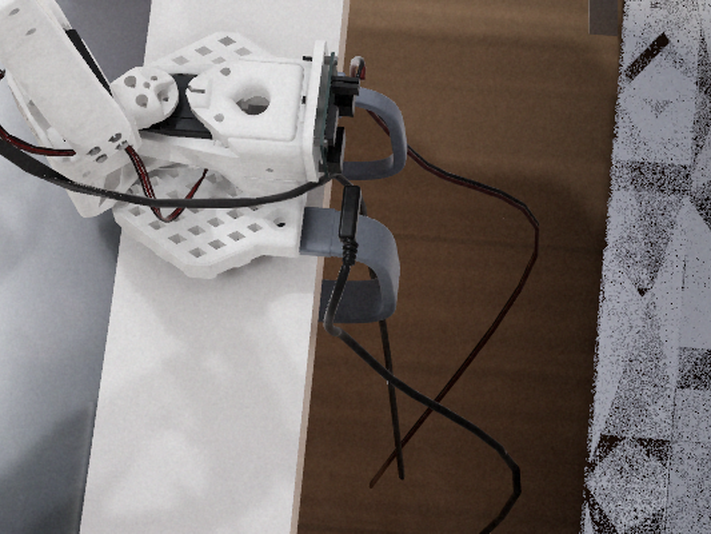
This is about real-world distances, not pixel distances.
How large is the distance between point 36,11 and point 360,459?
0.996 metres

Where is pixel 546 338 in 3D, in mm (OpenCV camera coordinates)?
(132, 49, 2074)

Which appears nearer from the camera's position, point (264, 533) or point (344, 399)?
point (264, 533)

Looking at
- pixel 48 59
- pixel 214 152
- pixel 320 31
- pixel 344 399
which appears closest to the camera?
pixel 48 59

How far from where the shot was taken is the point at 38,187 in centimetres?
133.8

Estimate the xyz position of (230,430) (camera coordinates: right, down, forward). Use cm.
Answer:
(-5.4, 7.0, 129.3)

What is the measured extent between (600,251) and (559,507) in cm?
18.6

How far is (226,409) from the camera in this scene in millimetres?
1297

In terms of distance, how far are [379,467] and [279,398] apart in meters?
0.762

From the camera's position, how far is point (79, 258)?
1.325 metres

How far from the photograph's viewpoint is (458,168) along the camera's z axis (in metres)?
2.122

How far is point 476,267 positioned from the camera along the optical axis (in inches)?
82.51

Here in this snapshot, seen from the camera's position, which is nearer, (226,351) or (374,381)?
(226,351)

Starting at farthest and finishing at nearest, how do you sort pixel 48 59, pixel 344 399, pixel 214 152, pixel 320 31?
pixel 344 399 > pixel 320 31 > pixel 214 152 > pixel 48 59

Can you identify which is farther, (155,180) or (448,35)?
(448,35)

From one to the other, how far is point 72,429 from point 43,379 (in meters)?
0.026

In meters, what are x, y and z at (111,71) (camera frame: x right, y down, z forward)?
(-0.110, -0.088, 1.354)

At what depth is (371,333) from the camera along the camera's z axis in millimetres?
2085

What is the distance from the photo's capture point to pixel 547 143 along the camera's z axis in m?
2.123

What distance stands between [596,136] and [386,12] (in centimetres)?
18.0

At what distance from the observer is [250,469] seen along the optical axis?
4.221 ft

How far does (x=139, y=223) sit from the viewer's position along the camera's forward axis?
1.291 meters

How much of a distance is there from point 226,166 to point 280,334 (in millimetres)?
85
